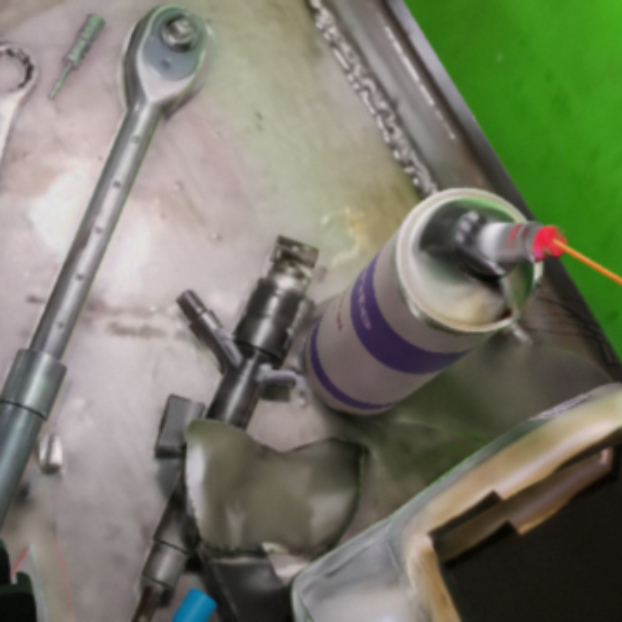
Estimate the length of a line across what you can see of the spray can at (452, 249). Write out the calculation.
Physical span: about 6.9 cm
Edge pixels: (433, 195), (486, 340)
Span in pixels = sqrt((486 - 433)^2 + (340 - 195)^2) = 154 px
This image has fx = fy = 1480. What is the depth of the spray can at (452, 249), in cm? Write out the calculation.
Depth = focal length * physical span / span in pixels = 1480 * 6.9 / 154 = 66.3 cm
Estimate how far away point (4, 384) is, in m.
0.796
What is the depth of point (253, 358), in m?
0.804
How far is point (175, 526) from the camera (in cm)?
77.7
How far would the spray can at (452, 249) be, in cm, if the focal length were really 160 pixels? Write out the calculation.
Depth = focal length * physical span / span in pixels = 160 * 6.9 / 154 = 7.2 cm
